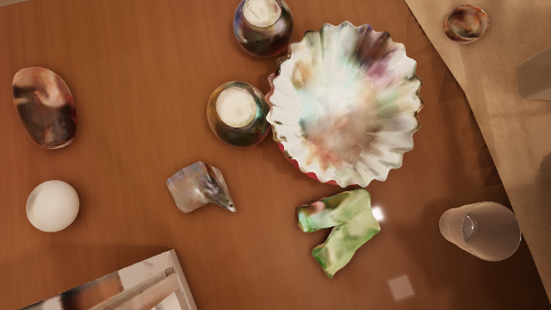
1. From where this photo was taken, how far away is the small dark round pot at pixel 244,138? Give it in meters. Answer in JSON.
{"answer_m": 0.326}
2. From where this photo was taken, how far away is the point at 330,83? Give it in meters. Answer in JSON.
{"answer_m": 0.352}
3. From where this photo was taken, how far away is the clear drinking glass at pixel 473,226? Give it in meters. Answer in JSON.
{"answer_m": 0.335}
